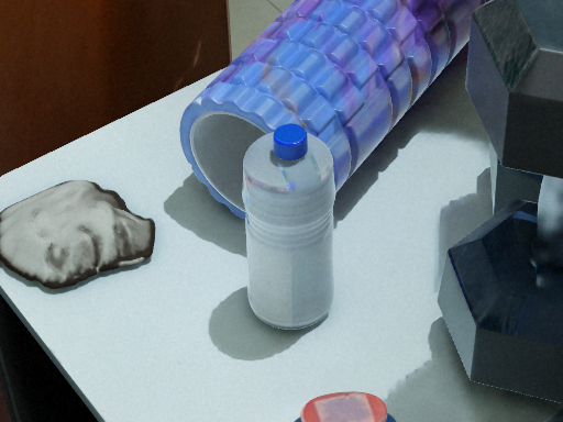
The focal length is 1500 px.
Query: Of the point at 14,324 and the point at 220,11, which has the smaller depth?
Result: the point at 14,324
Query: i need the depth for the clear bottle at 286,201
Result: 1.06 meters
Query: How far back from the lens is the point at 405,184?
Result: 1.27 meters
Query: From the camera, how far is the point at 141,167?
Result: 1.29 meters
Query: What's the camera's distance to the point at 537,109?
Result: 0.89 meters
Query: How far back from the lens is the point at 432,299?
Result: 1.18 meters
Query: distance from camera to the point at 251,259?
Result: 1.13 meters
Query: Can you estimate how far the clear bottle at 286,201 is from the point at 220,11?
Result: 0.58 meters
